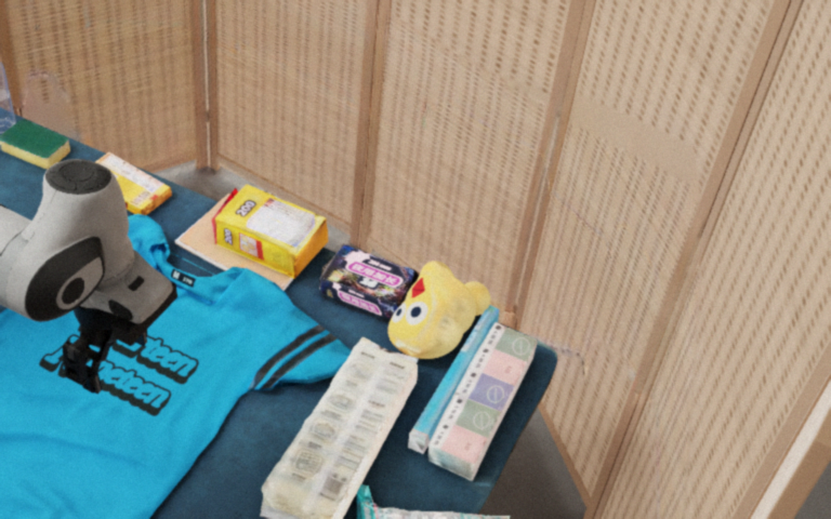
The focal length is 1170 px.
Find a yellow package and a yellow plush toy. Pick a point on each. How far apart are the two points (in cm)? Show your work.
Yellow package: pixel (248, 229), depth ≈ 194.3 cm
Yellow plush toy: pixel (445, 309), depth ≈ 184.0 cm
Difference in the image plane ≈ 35.0 cm
Depth difference = 194.3 − 184.0 = 10.3 cm
Distance = √(difference in the image plane² + depth difference²) = √(35.0² + 10.3²) = 36.5 cm
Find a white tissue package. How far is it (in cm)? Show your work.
Location: (326, 467)
Opposite edges: (306, 419), (376, 457)
Size in pixels = √((376 − 306)² + (457 − 419)²) = 80 px
Real size ≈ 11.7 cm
Depth = focal length × real size ÷ size in pixels = 1170 × 11.7 ÷ 80 = 171.1 cm
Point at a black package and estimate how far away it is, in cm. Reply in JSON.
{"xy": [369, 276], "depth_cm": 193.9}
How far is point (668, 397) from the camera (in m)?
2.042
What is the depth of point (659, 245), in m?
2.049
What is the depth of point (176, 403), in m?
1.787
